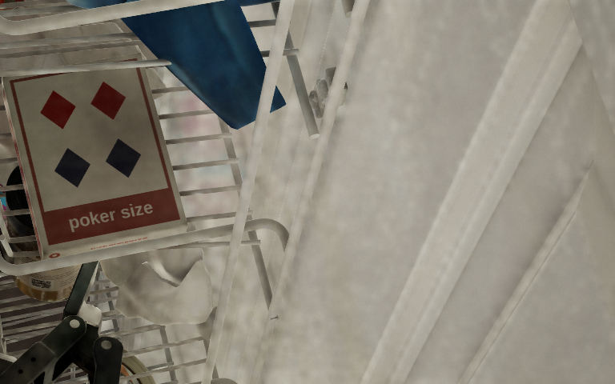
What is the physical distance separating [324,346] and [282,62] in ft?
0.384

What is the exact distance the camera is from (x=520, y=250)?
0.511 m

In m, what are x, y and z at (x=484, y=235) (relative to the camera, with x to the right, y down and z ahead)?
(0.052, 0.013, 0.543)

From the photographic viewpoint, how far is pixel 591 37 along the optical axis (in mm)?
409

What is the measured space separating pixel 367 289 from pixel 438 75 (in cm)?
14.9

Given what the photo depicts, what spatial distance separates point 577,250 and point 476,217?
0.088 meters

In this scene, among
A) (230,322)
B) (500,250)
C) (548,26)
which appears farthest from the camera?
(230,322)

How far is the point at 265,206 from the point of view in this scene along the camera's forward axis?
869mm

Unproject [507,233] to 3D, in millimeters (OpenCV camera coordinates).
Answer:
(56, 12, 520)

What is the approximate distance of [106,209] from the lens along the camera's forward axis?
2.679ft

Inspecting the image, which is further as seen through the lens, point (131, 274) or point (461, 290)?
point (131, 274)

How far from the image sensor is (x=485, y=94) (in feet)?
1.604

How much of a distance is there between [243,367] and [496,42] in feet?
1.688

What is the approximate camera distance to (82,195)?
2.683ft

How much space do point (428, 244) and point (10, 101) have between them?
316 mm

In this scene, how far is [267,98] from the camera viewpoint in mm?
641

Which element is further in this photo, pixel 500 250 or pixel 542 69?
pixel 500 250

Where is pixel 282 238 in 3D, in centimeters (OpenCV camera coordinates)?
(-1.0, 1.9, 77.0)

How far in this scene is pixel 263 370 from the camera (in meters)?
0.905

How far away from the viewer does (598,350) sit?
44.9cm

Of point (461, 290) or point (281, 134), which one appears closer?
point (461, 290)

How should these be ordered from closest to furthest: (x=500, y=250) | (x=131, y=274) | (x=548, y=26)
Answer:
(x=548, y=26) < (x=500, y=250) < (x=131, y=274)
